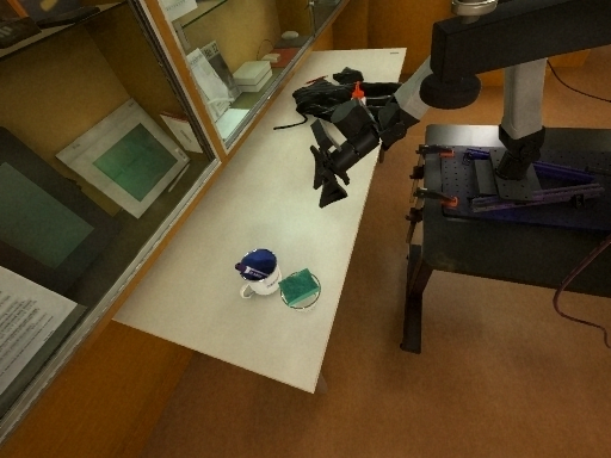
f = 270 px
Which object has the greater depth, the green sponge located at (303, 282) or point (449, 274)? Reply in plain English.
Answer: Point (449, 274) is deeper.
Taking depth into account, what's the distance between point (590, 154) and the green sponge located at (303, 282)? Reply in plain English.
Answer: 886 mm or so.
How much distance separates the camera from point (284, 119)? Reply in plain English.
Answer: About 1286 mm from the camera.
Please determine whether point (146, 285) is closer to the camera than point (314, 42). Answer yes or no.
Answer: yes
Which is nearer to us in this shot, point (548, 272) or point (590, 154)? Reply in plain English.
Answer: Pretty sure it's point (548, 272).
